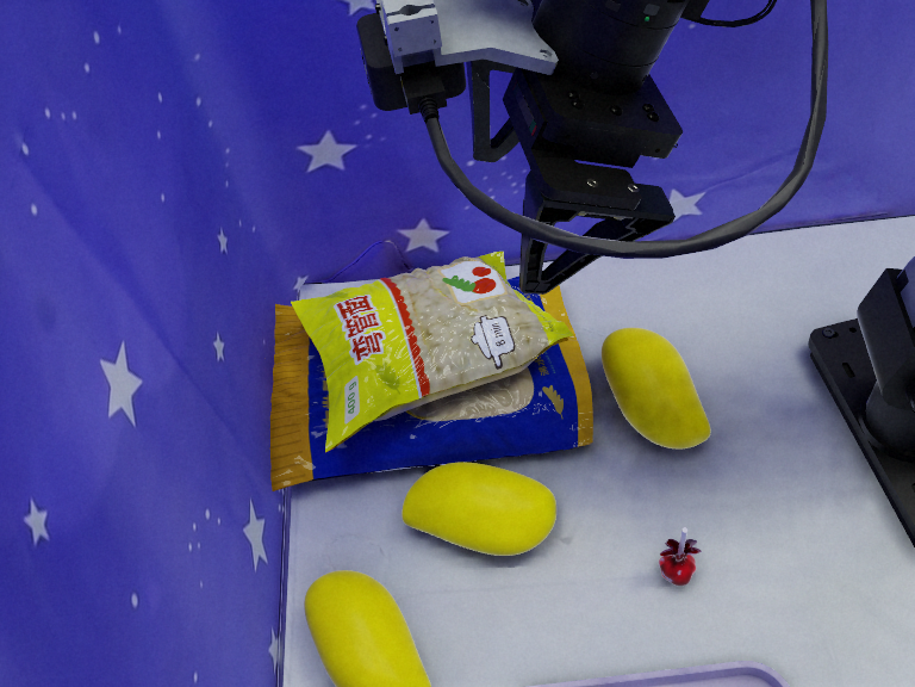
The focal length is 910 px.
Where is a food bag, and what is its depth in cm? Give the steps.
Location: (440, 325)
Endpoints: (325, 372), (547, 313)
Apparent size = sqrt((547 - 325)^2 + (372 - 313)^2) = 230 px
True size ≈ 18.4 cm
Distance = focal length * true size / apparent size = 910 * 18.4 / 230 = 72.8 cm
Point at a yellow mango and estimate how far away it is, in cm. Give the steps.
Location: (371, 629)
Endpoints: (318, 654), (405, 619)
Apparent size = sqrt((405 - 318)^2 + (654 - 619)^2) = 94 px
True size ≈ 6.3 cm
Distance = focal length * true size / apparent size = 910 * 6.3 / 94 = 61.0 cm
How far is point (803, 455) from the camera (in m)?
0.705
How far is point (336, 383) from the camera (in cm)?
69.4
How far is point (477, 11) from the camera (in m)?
0.387
